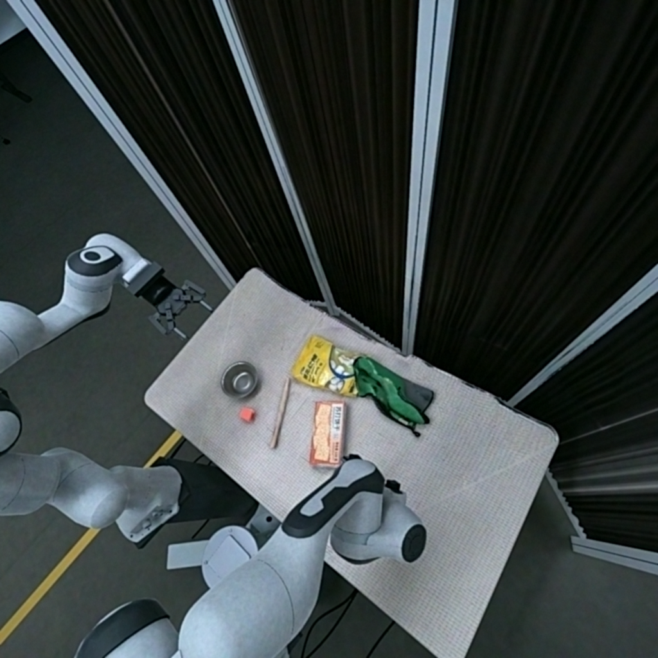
Question: What's the camera's distance to the yellow marshmallow bag at (x=324, y=369)?
A. 204.3 cm
B. 117.9 cm
Answer: B. 117.9 cm

Question: Measured from the camera, is the steel bowl at (x=232, y=379) farther than the surface at (x=274, y=90)?
A. No
B. Yes
Answer: B. Yes

Question: Along the viewing direction, how far away is the surface at (x=586, y=142)?
A. 33.0 cm
B. 58.9 cm
Answer: B. 58.9 cm

Question: Give an estimate of the distance between the yellow marshmallow bag at (x=324, y=369) and the steel bowl at (x=232, y=379).
A. 16.5 cm
B. 147.4 cm
C. 34.3 cm
D. 71.1 cm
Answer: C. 34.3 cm

Question: How far is the surface at (x=437, y=89) from me, looking through this camera?
A. 41.3 cm
B. 18.3 cm
C. 27.5 cm
D. 62.2 cm
Answer: D. 62.2 cm

Question: Which is the far one, the surface at (x=227, y=407) or the surface at (x=234, y=15)?
A. the surface at (x=234, y=15)
B. the surface at (x=227, y=407)
Answer: B. the surface at (x=227, y=407)

